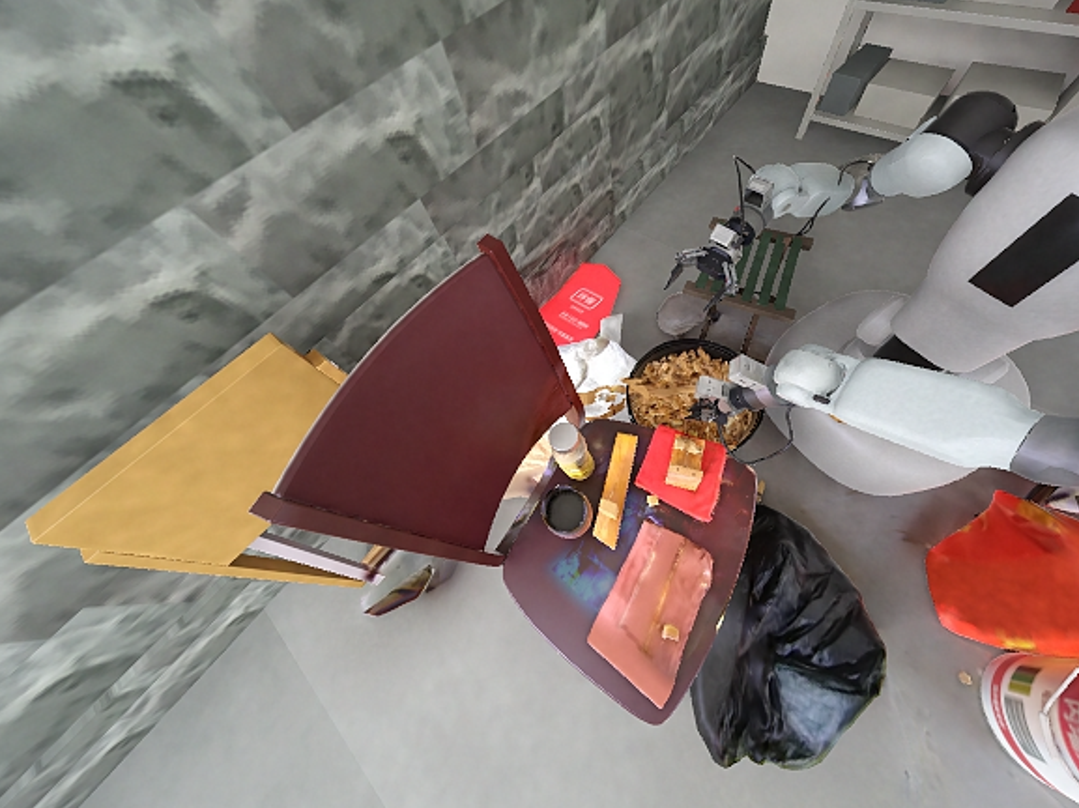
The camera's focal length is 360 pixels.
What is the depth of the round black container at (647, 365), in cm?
96.3
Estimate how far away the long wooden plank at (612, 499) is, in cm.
73.3
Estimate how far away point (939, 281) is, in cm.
63.0
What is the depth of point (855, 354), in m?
0.93
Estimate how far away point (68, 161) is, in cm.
48.8
